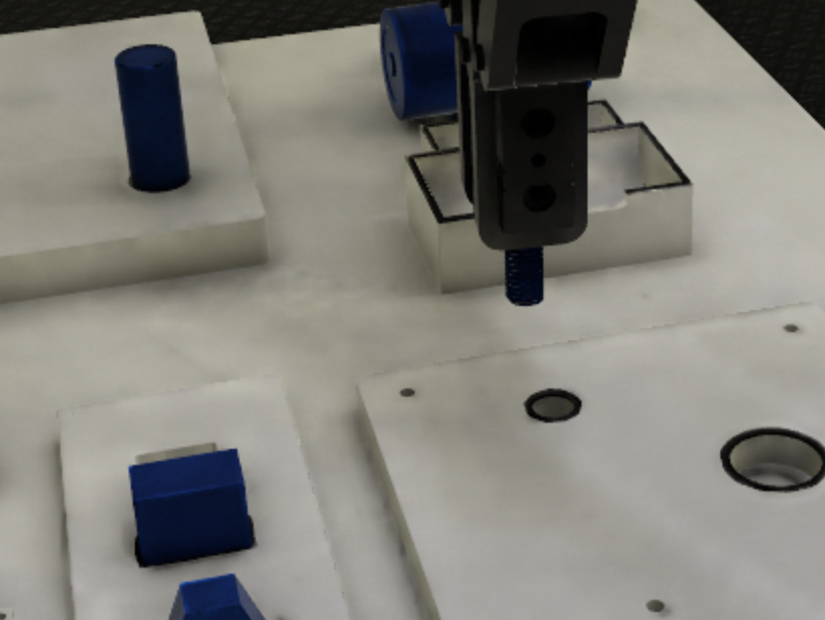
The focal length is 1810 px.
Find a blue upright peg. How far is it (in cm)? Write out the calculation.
Position in the image: (147, 63)
Opposite edges: (143, 44), (161, 191)
Size in the image = sqrt((161 - 143)^2 + (191 - 44)^2) = 148 px
True size: about 3.9 cm
Depth = focal length * true size / size in the image = 1810 * 3.9 / 148 = 47.7 cm
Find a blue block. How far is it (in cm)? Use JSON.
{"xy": [200, 618], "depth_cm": 31.2}
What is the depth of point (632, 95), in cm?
55.2
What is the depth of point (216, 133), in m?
0.508
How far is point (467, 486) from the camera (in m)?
0.366
